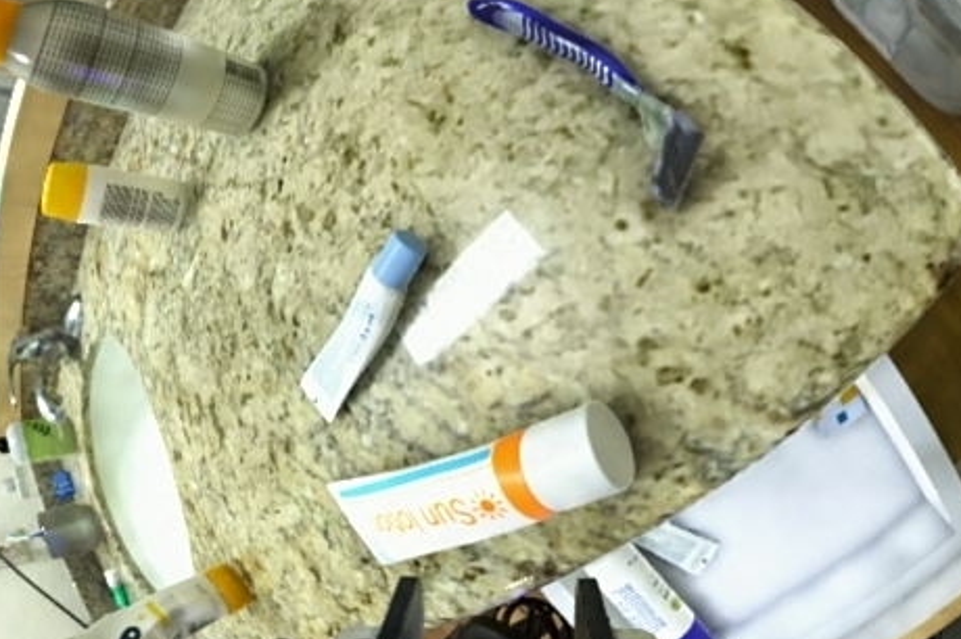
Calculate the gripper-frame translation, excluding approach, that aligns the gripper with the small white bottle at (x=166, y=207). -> left: 24.9 centimetres, up: 16.5 centimetres
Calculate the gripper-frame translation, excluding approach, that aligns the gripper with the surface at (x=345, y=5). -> left: 9.2 centimetres, up: 27.2 centimetres
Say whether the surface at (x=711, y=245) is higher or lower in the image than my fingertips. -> higher
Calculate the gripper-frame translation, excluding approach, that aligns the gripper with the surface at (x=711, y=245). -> right: 7.6 centimetres, up: 12.0 centimetres
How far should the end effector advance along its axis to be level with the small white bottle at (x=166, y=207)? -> 14.1 centimetres
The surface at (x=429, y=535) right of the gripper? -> no
